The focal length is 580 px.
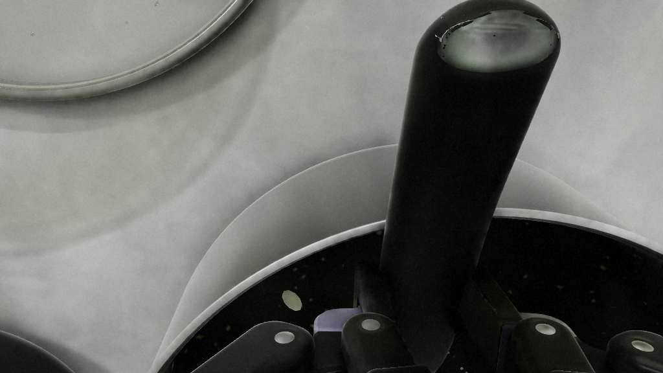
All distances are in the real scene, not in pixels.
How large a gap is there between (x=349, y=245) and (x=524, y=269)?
0.084 metres

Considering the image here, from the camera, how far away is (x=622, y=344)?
0.120 m

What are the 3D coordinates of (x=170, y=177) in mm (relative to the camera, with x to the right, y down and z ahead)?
(-72, -4, 260)

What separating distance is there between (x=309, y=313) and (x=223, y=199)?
6.8 centimetres

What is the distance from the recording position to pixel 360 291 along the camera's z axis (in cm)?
14.9

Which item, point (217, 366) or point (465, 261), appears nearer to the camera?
point (217, 366)

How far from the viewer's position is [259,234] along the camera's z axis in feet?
0.633

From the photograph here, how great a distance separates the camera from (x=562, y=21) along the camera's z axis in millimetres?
246

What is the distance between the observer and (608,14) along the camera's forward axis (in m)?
0.246

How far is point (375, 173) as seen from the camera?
20.1 cm

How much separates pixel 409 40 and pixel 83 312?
19.8cm

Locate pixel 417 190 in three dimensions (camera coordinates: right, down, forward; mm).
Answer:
(19, 1, 126)

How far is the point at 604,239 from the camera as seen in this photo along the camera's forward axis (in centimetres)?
25.9

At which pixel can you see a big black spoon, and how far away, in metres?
(466, 105), 0.107 metres

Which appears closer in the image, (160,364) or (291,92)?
(160,364)

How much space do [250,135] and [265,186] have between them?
2.4 cm

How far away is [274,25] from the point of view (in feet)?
0.799

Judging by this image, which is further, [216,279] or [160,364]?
[216,279]
